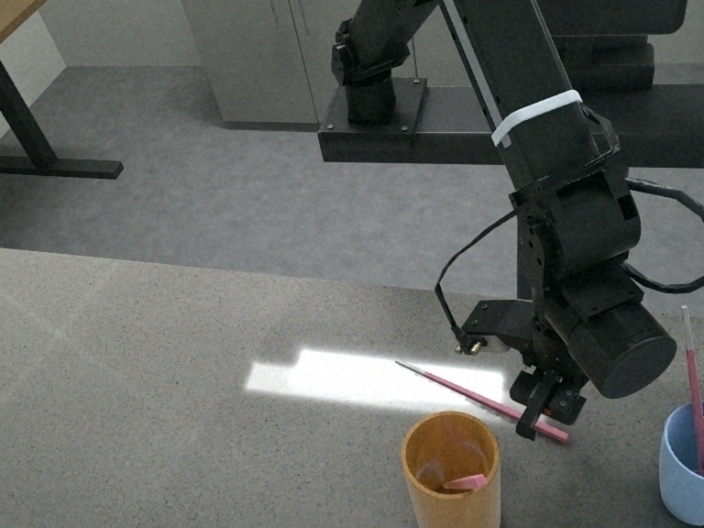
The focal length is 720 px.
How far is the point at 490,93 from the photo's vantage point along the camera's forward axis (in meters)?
0.505

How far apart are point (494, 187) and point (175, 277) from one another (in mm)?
1560

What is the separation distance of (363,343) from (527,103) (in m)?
0.441

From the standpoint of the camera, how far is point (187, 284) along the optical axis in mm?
985

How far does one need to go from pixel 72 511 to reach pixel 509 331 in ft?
1.664

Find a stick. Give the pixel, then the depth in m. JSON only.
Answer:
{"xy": [499, 408], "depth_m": 0.764}

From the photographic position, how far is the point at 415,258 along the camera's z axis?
2.197 m

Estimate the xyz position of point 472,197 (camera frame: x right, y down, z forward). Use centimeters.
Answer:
(39.4, -21.7, 234.4)

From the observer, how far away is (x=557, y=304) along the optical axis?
1.734 feet

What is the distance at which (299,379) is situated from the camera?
844 mm

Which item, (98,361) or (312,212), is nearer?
(98,361)

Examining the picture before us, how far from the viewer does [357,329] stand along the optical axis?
0.881 metres

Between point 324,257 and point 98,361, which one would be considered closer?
point 98,361

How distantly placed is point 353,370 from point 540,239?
0.398 metres

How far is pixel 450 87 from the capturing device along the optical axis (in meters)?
0.960

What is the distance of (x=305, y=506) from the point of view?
0.733 metres

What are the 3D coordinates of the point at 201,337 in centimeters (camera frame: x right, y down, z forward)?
(-19.2, 9.4, 91.4)

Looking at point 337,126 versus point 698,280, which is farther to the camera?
point 337,126
